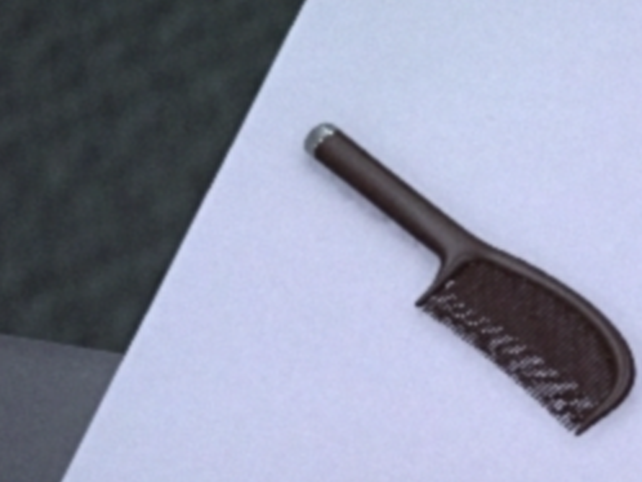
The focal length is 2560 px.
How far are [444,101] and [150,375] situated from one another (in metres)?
0.199

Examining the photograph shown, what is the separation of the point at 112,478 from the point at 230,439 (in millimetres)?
54

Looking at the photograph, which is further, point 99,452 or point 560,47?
point 560,47

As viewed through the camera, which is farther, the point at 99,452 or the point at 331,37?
the point at 331,37

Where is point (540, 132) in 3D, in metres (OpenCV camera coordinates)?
(0.103, -0.051, 1.201)

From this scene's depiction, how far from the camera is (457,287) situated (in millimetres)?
1146

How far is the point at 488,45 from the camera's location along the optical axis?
4.076 ft

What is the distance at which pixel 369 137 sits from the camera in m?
1.218

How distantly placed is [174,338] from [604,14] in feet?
0.880

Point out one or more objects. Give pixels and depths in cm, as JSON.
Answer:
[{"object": "brown comb", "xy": [462, 271], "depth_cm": 115.2}]

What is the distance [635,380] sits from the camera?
1.102m

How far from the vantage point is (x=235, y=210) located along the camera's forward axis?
3.952ft

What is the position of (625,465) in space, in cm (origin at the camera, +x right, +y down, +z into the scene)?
(12.8, 9.5, 107.6)

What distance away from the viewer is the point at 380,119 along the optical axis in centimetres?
122.4

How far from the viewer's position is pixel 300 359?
1.143 meters

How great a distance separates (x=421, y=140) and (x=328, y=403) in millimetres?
154

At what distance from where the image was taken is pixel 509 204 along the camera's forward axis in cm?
117.7
